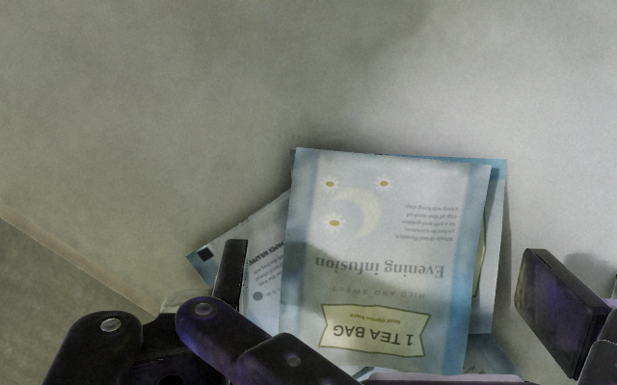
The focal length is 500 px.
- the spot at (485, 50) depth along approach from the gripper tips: 0.5 inches
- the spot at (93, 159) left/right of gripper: Left
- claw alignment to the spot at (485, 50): Right by 1.4 inches, up by 2.6 inches
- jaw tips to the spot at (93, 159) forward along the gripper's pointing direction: 0.6 inches
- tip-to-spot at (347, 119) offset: Left by 0.4 inches, up by 1.7 inches, forward by 0.6 inches
